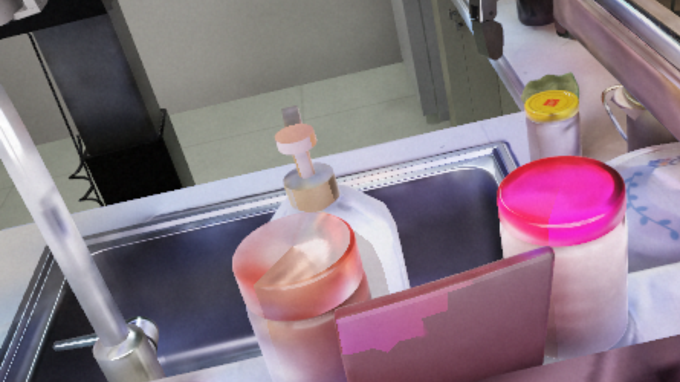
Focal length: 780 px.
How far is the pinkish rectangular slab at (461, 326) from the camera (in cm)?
45.3
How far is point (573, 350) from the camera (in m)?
0.501
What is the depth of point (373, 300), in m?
0.431
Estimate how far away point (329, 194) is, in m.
0.558
